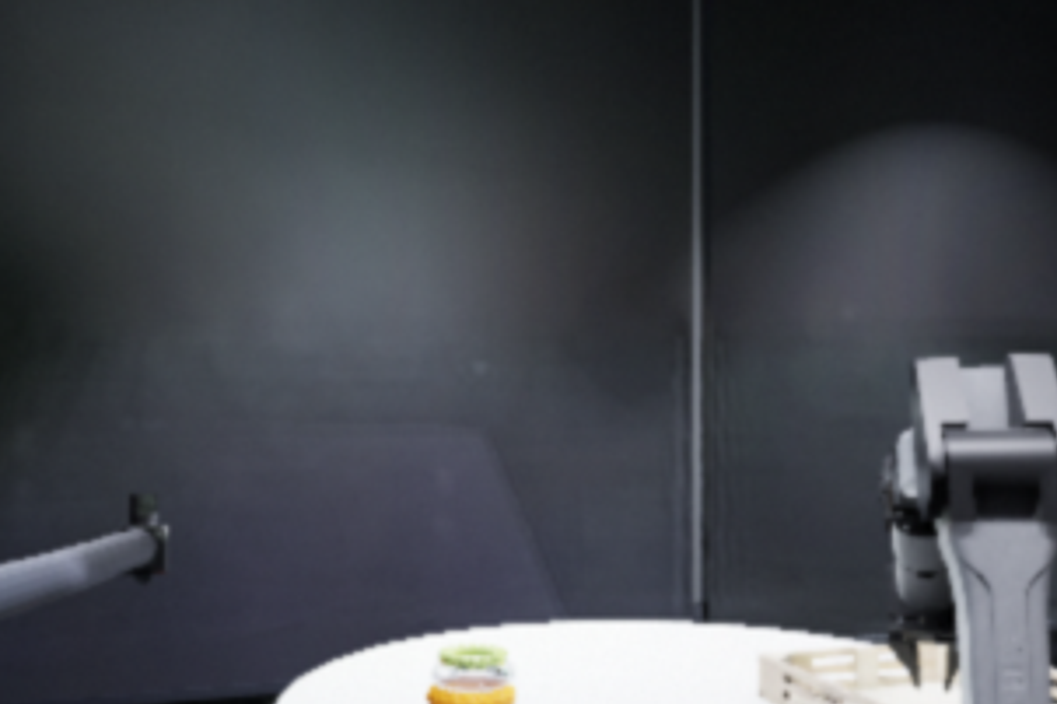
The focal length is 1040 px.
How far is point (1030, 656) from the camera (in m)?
0.655
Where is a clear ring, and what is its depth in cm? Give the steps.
Location: (484, 681)
Opposite edges: (431, 677), (514, 677)
Size in pixels = 514 - 431 = 83 px
True size ≈ 8.0 cm
Distance = focal length * true size / size in pixels = 1040 * 8.0 / 83 = 100.2 cm
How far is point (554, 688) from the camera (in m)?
1.314
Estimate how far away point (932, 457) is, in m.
0.688
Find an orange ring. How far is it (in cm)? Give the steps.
Location: (435, 698)
Opposite edges: (427, 703), (514, 699)
Size in pixels = sqrt((514 - 427)^2 + (703 - 699)^2) = 87 px
True size ≈ 8.5 cm
Distance = focal length * true size / size in pixels = 1040 * 8.5 / 87 = 101.6 cm
